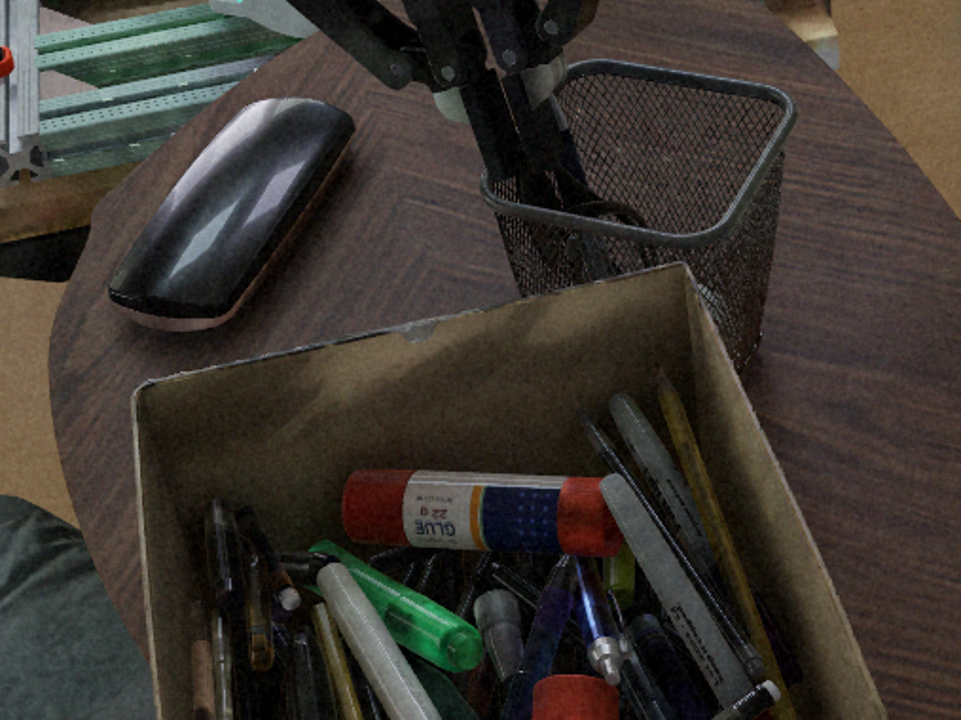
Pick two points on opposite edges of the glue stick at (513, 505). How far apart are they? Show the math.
Actual size ≈ 2.7 cm
Edges: (511, 551), (515, 473)
Size in pixels = √((515 − 511)² + (551 − 473)²) = 78 px
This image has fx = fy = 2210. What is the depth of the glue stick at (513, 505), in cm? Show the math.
Depth = focal length × actual size ÷ size in pixels = 2210 × 2.7 ÷ 78 = 76.5 cm
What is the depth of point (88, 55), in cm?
146.2
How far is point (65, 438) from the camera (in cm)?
92.0
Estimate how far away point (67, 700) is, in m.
1.453
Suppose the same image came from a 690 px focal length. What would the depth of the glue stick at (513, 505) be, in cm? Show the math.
Depth = focal length × actual size ÷ size in pixels = 690 × 2.7 ÷ 78 = 23.9 cm
